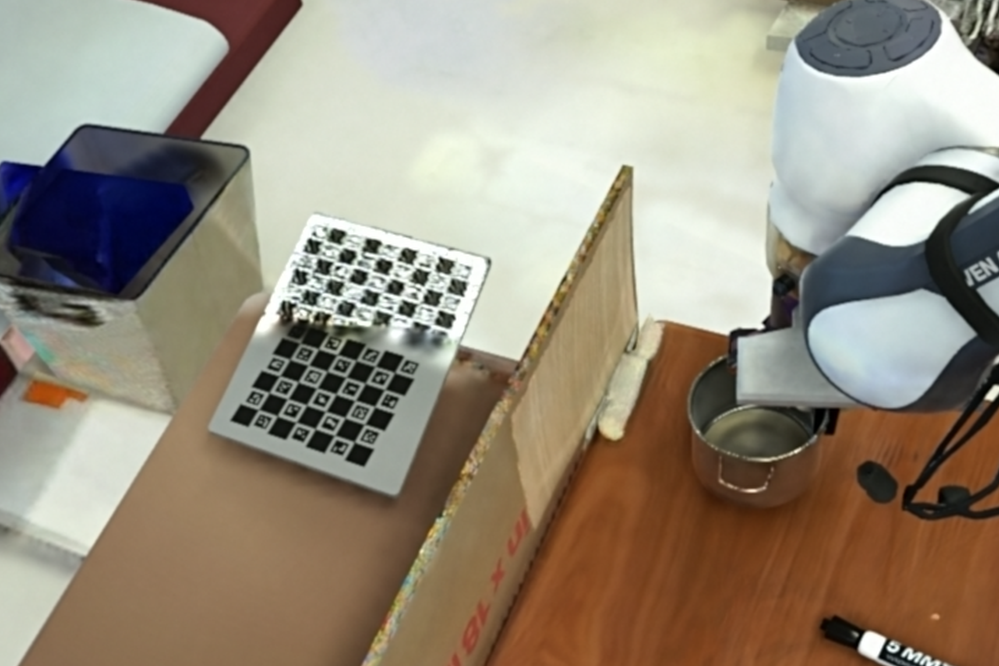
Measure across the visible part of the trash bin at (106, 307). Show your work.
True span ≈ 41.4 cm
Opposite edges: (80, 385), (156, 132)
Span in the image = √((156 − 80)² + (385 − 132)²) = 264 px
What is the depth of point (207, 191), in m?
2.23
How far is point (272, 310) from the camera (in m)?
1.36
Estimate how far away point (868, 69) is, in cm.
70.2
